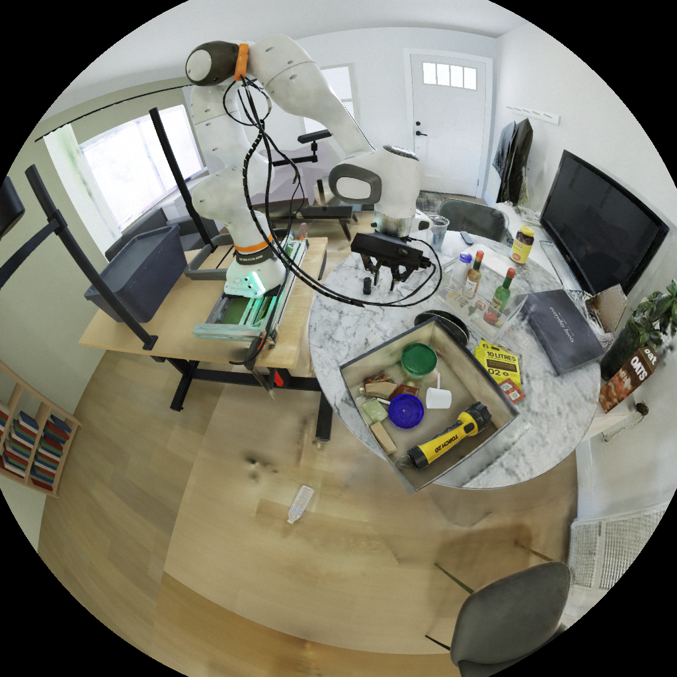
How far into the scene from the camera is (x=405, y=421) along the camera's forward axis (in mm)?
559

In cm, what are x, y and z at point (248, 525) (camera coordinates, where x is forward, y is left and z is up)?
(99.5, 45.8, -95.2)

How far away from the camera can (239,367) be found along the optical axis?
160.8cm

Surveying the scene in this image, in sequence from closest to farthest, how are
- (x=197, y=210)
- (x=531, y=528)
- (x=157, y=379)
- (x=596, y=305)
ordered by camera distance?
(x=197, y=210)
(x=596, y=305)
(x=531, y=528)
(x=157, y=379)

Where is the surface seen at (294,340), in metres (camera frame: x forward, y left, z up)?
(0.683, 0.119, -0.006)

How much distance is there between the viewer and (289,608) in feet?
2.313

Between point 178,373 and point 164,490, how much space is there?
860 millimetres

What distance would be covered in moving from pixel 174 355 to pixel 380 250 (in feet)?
2.237

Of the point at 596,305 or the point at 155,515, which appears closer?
the point at 596,305

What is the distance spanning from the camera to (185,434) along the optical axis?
4.377 feet

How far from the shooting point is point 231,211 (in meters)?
0.527

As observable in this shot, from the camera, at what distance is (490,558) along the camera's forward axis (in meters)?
0.736

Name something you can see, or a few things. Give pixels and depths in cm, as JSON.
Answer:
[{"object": "snack box", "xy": [615, 396], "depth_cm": 50.2}, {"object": "yellow black torch light", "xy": [459, 430], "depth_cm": 47.9}, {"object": "chair", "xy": [484, 587], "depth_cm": 43.3}, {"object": "water bottle", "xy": [306, 490], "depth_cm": 104.8}, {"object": "blue round lid", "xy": [402, 416], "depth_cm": 56.5}, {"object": "dark grey flat box", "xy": [572, 344], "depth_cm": 56.6}]

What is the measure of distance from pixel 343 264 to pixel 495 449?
803mm

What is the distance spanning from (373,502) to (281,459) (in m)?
0.519

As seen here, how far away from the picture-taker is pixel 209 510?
1042 millimetres

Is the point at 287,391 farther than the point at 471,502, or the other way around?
the point at 287,391

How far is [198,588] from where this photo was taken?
0.738 metres
